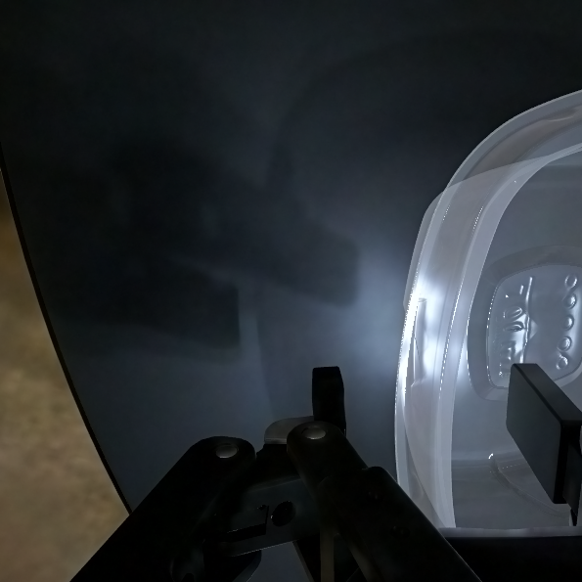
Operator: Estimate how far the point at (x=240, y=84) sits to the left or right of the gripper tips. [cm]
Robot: 5.3 cm left
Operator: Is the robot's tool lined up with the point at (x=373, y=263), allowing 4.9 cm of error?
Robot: Yes
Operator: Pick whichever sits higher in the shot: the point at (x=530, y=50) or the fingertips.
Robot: The point at (x=530, y=50)
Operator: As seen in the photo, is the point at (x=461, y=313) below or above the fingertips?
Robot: Above
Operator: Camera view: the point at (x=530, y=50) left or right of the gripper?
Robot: Right
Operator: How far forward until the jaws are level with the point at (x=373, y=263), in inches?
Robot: 1.6 in
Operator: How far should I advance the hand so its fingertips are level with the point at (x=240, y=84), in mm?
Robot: 26 mm
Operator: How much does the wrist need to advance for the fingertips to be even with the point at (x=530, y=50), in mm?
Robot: 62 mm
